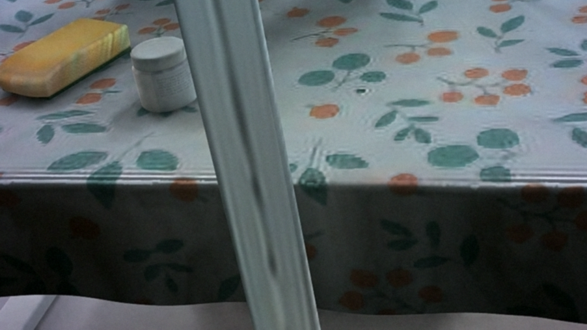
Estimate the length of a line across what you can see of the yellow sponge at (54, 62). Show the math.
Actual size ≈ 12.5 cm
Edges: (7, 91), (119, 24)
Size in the image = sqrt((119 - 7)^2 + (91 - 24)^2) = 131 px
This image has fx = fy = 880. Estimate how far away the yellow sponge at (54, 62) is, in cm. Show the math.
Distance = focal length * actual size / size in the image = 880 * 12.5 / 131 = 84.0 cm
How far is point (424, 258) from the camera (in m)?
0.64
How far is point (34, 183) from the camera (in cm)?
67.3
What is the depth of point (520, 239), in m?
0.61
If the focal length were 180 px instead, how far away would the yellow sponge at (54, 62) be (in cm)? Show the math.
Distance = focal length * actual size / size in the image = 180 * 12.5 / 131 = 17.2 cm
